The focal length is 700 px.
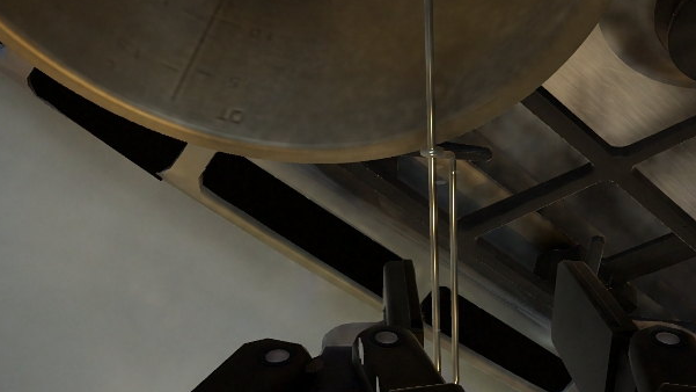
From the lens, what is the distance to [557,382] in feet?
1.533

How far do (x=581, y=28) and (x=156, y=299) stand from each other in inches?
11.22

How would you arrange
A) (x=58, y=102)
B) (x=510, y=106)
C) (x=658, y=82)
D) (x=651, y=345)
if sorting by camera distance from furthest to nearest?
(x=658, y=82) → (x=58, y=102) → (x=510, y=106) → (x=651, y=345)

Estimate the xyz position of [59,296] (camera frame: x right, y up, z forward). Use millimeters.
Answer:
(-139, -48, 345)

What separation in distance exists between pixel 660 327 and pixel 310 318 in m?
0.323

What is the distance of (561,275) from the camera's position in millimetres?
162

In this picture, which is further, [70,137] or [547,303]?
[547,303]

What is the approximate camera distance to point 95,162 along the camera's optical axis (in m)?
0.385

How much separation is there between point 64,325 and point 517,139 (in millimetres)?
275

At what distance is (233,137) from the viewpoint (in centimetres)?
20.8

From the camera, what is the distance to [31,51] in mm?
195

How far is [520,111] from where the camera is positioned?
418 mm

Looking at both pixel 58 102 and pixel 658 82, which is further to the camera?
pixel 658 82

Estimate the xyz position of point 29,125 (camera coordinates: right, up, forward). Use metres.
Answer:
(-0.164, 0.036, 0.370)

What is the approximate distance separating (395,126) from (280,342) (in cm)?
9.1

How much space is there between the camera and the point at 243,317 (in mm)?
404

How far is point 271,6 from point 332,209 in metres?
0.156

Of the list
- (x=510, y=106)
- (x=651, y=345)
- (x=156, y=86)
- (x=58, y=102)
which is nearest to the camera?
(x=651, y=345)

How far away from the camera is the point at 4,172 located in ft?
1.157

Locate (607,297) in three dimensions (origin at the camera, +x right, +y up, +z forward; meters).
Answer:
(0.054, -0.021, 0.143)

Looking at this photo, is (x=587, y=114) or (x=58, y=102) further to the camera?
(x=587, y=114)

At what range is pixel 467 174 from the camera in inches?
16.48

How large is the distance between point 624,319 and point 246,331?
0.967 feet
